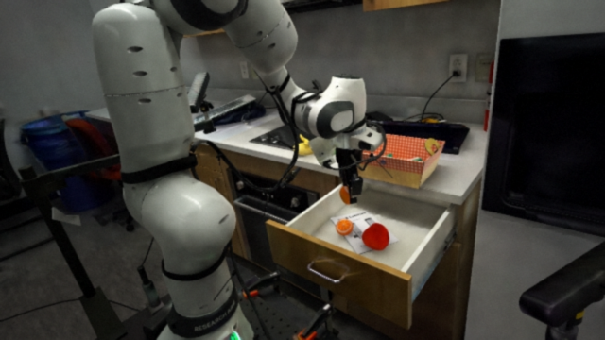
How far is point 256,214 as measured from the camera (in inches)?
65.66

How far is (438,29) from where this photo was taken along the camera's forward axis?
137.4 centimetres

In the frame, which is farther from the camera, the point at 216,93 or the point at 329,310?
the point at 216,93

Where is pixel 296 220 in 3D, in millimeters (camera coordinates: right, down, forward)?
(-19, 159, 1042)

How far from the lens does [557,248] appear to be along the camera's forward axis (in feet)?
2.193

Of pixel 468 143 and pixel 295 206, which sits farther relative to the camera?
pixel 295 206

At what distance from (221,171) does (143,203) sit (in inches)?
50.65

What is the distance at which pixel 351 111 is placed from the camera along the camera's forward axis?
758 millimetres

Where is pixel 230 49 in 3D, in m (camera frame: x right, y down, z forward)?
(-0.497, -0.828, 2.271)

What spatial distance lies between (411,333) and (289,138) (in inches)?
38.15

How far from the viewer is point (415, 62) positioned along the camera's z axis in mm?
1489

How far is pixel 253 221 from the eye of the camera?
1.712 metres

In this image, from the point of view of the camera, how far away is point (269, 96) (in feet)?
7.138

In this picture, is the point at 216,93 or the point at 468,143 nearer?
the point at 468,143

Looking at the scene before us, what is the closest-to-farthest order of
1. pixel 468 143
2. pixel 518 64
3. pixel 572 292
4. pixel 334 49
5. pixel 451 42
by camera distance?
1. pixel 572 292
2. pixel 518 64
3. pixel 468 143
4. pixel 451 42
5. pixel 334 49

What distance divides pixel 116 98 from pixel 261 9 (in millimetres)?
263

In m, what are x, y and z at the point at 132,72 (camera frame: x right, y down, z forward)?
(-0.215, -0.124, 0.420)

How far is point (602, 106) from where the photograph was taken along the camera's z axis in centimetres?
56.9

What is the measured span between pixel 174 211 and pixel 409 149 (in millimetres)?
859

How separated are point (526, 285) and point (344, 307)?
0.939 metres

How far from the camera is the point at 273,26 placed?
1.828ft

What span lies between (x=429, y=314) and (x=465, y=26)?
43.93 inches

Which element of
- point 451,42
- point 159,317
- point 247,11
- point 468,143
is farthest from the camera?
point 451,42
